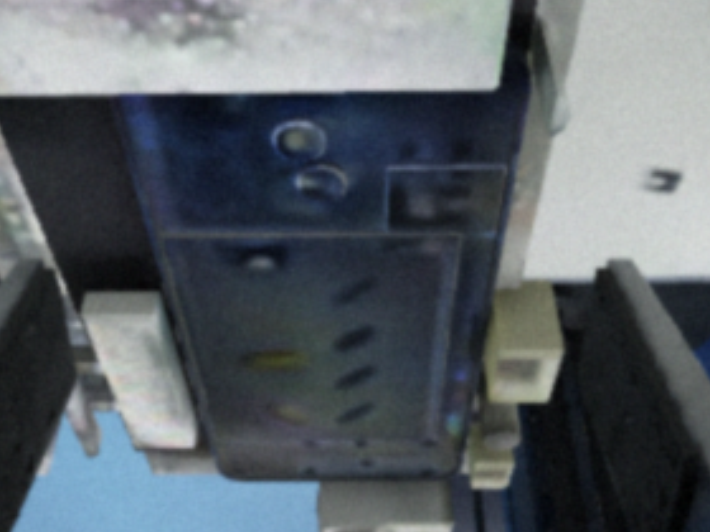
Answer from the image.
Work out how far the surface at (x=455, y=300) is from the camera's viewpoint. Measure in cm. Just the number. -> 19.9
What's the depth to the surface at (x=264, y=330), in cm? Just the number. -> 20.6
what is distance of the surface at (x=612, y=92) to the camera
Measure in cm. Just the number. -> 27.4
Which one is less deep in the scene, the surface at (x=455, y=135) or the surface at (x=191, y=89)? -> surface at (x=191, y=89)
How far would I have to move to get from the surface at (x=455, y=300) to the surface at (x=264, y=330) in a straight line, in cm? Just the number. -> 4.6
Quick sanity check: the surface at (x=518, y=1) more than 30 cm out from the camera? -> No
